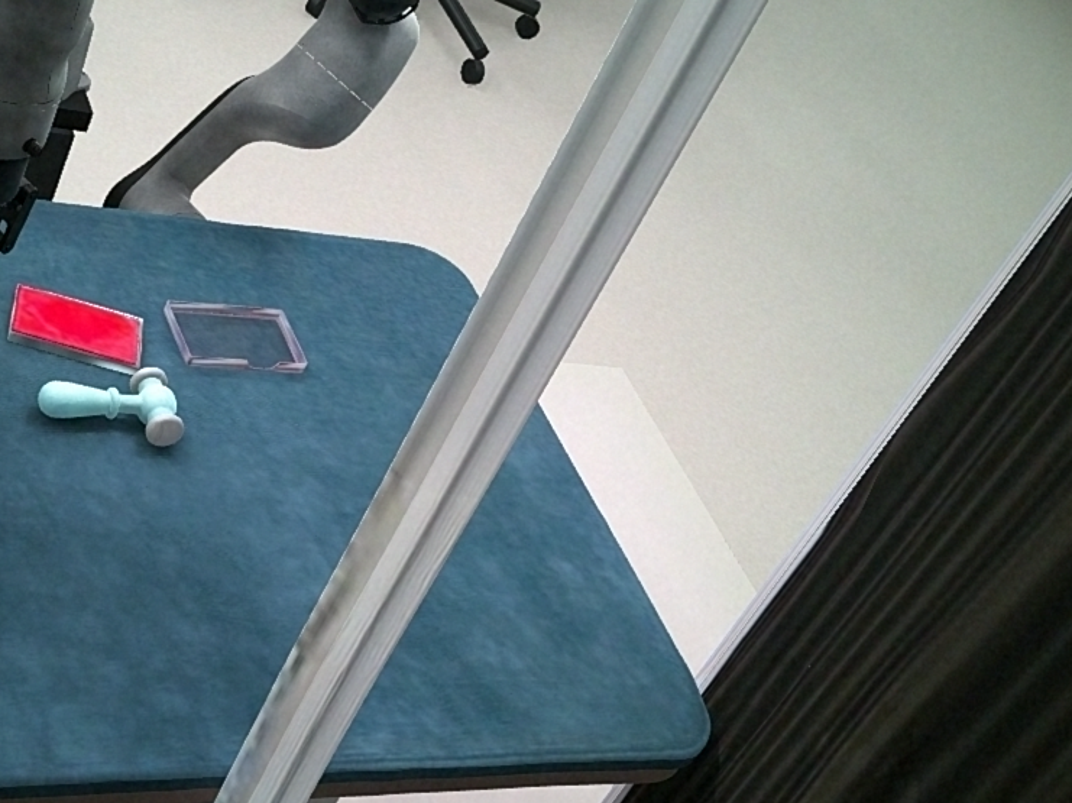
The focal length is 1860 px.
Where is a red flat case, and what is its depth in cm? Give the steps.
Pixel: (101, 339)
Edge pixels: (11, 311), (141, 348)
Size in the image = √((141 - 11)² + (348 - 311)²) = 135 px
Actual size ≈ 12.3 cm
Distance from the camera = focal length × actual size / size in the image = 1860 × 12.3 / 135 = 169.5 cm
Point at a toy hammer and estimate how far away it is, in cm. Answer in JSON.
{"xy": [161, 417], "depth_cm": 162.1}
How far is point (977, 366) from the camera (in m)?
1.427
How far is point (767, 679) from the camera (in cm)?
160.6
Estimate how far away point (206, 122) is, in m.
2.067
